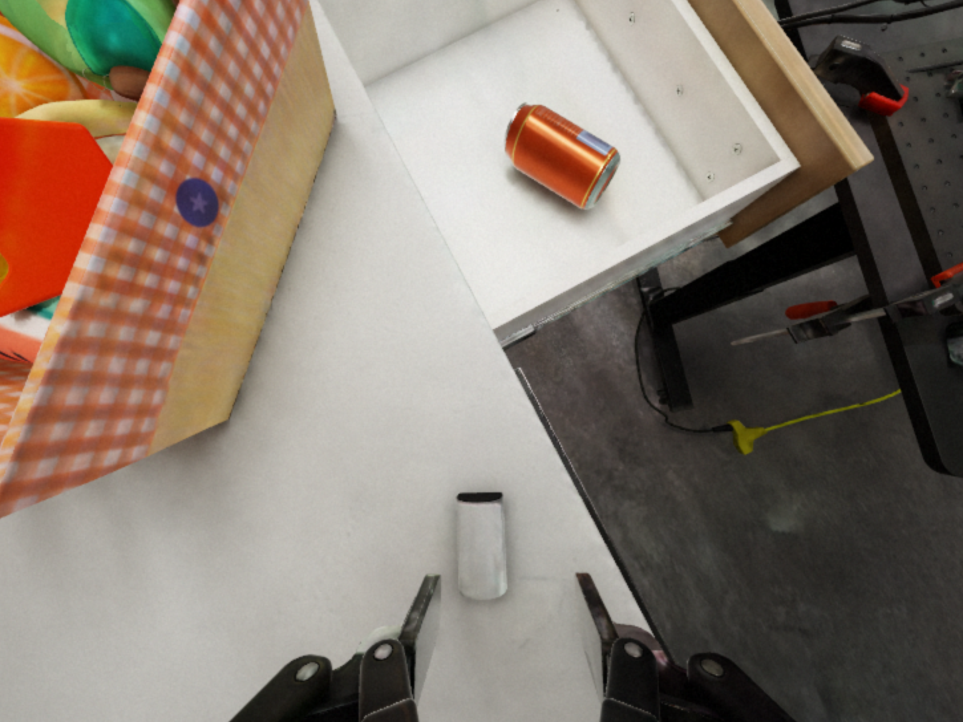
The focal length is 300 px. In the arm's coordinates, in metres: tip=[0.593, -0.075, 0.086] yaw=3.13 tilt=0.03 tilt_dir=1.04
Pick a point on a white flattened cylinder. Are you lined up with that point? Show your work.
White flattened cylinder: at (476, 518)
Where the gripper would land: (508, 533)
Offset right in the picture ≈ -0.018 m
Offset up in the picture ≈ 0.016 m
Picture right, in the arm's axes = (cos(yaw), sin(yaw)) = (cos(3.13), sin(3.13)) = (-1.000, 0.012)
Picture up, in the arm's axes = (-sin(yaw), cos(yaw)) = (-0.012, -1.000)
Move = offset right × picture right + offset up × picture up = -0.018 × (-1.000, 0.012) + 0.016 × (-0.012, -1.000) = (0.018, -0.016) m
Target = tip + move = (0.593, -0.075) + (0.018, -0.016) = (0.611, -0.091) m
Distance to move = √(0.018² + (-0.016)²) = 0.024 m
Lined up (within 0.02 m)? 0.024 ≥ 0.02, so no
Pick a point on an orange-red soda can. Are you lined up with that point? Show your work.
Orange-red soda can: at (530, 153)
Where the gripper would land: (508, 533)
Offset right in the picture ≈ 0.025 m
Offset up in the picture ≈ 0.337 m
Picture right, in the arm's axes = (cos(yaw), sin(yaw)) = (cos(3.13), sin(3.13)) = (-1.000, 0.012)
Picture up, in the arm's axes = (-sin(yaw), cos(yaw)) = (-0.012, -1.000)
Move = offset right × picture right + offset up × picture up = 0.025 × (-1.000, 0.012) + 0.337 × (-0.012, -1.000) = (-0.029, -0.337) m
Target = tip + move = (0.593, -0.075) + (-0.029, -0.337) = (0.564, -0.412) m
Distance to move = √((-0.029)² + (-0.337)²) = 0.338 m
Lined up (within 0.02 m)? 0.338 ≥ 0.02, so no
